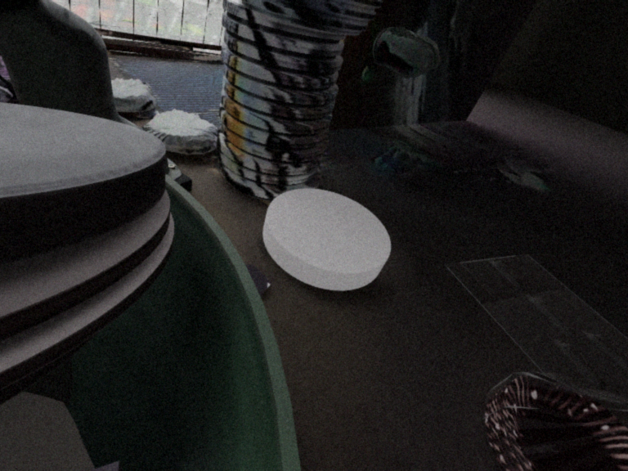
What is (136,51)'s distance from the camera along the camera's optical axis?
1.07 meters

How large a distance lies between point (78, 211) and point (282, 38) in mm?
495

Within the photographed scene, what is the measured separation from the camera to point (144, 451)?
0.26 meters

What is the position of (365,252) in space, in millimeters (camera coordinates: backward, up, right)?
(-507, -27, 79)

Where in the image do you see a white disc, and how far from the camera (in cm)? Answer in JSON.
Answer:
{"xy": [301, 223], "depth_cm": 51.7}

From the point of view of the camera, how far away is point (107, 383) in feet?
0.95

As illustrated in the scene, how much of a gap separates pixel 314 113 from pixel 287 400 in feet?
1.74

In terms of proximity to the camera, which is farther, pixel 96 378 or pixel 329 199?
pixel 329 199

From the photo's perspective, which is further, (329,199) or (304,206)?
(329,199)

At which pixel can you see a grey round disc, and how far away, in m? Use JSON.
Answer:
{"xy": [32, 195], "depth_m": 0.080}

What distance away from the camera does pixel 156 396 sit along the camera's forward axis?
11.56 inches

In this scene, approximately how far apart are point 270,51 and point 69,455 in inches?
21.78

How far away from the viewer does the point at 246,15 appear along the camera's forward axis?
477 mm

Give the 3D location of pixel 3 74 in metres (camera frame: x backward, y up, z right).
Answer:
(-0.614, 0.356, -0.687)

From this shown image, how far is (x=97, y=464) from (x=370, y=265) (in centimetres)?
38.9

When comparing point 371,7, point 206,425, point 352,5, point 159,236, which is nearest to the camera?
point 159,236

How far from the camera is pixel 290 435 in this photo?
0.347 feet

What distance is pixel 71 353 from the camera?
9.7 cm

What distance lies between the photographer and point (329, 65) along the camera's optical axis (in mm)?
542
